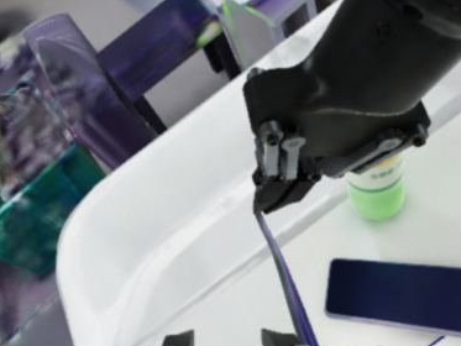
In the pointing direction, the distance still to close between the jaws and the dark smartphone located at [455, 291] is 10 inches.
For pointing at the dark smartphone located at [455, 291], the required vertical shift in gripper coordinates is down.
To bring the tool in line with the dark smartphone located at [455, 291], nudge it right.
